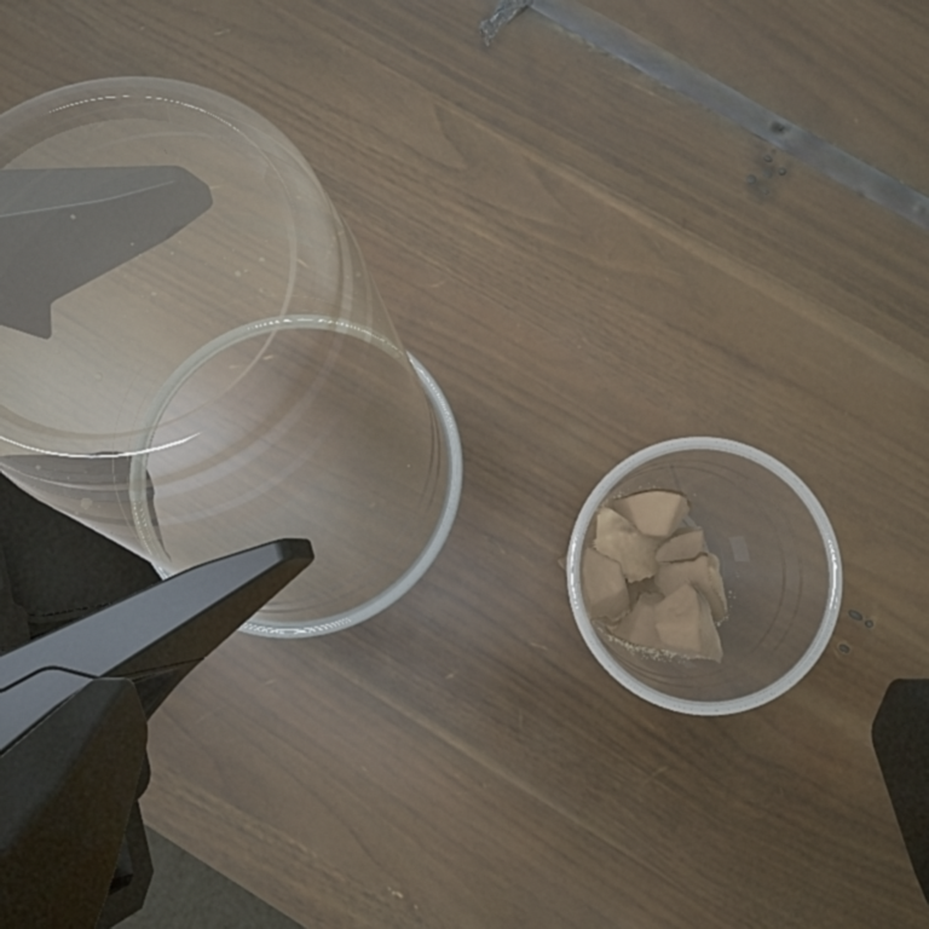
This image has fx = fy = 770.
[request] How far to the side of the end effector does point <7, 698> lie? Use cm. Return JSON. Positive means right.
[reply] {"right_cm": -7.9}
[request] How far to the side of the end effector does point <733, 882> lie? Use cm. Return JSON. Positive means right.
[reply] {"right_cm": 12.5}
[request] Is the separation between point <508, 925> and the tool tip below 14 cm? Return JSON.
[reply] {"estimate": false}
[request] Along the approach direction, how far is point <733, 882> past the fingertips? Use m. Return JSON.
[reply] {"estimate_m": 0.146}
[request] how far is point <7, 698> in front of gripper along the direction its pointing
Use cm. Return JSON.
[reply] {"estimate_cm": 2.3}
